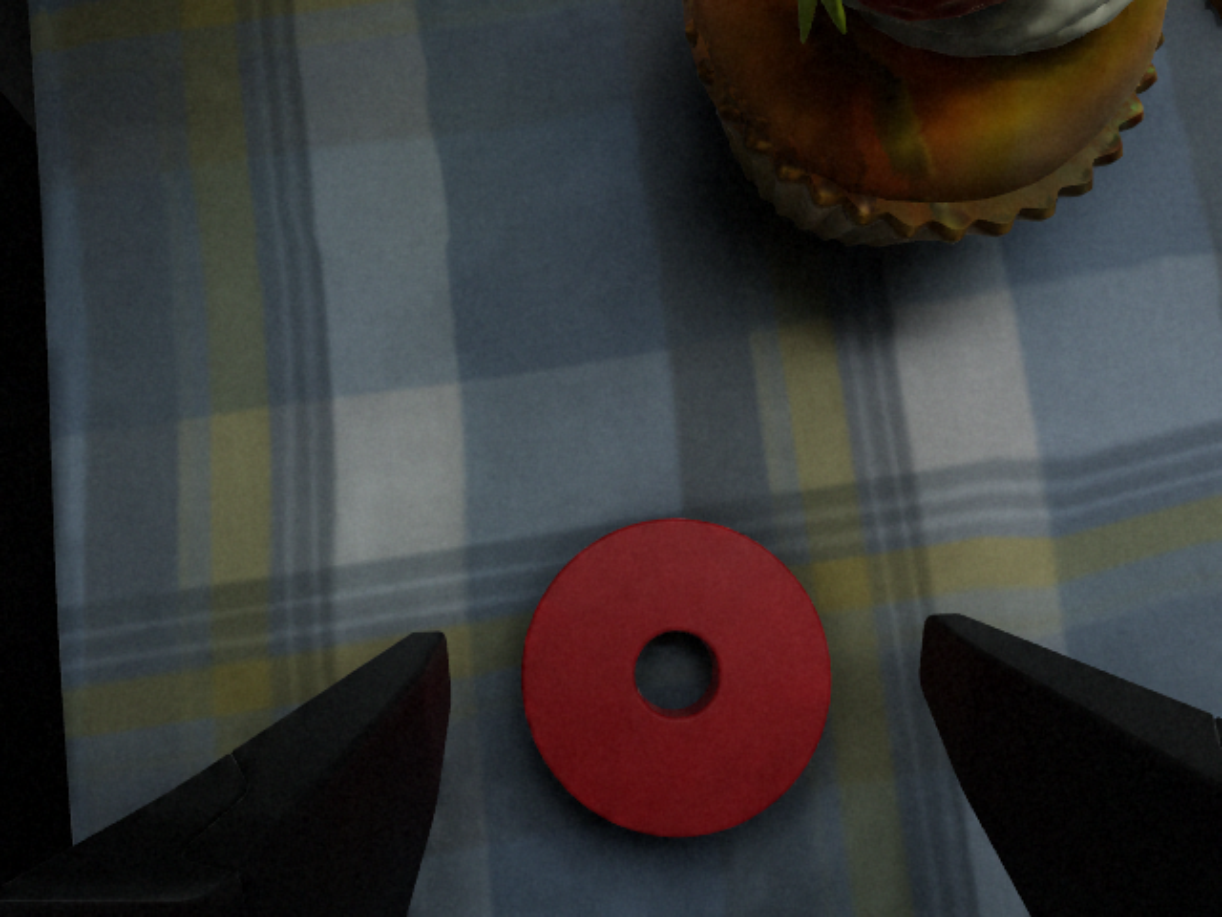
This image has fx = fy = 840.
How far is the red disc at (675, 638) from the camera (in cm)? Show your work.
True size ≈ 4.4 cm
Edges: (675, 518), (675, 836)
Size in the image = 836 − 518 = 318 px
Depth = focal length × true size / size in the image = 840 × 4.4 / 318 = 11.6 cm
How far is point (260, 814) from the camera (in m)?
0.062
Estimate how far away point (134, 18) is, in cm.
13.9
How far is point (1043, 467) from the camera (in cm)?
13.1
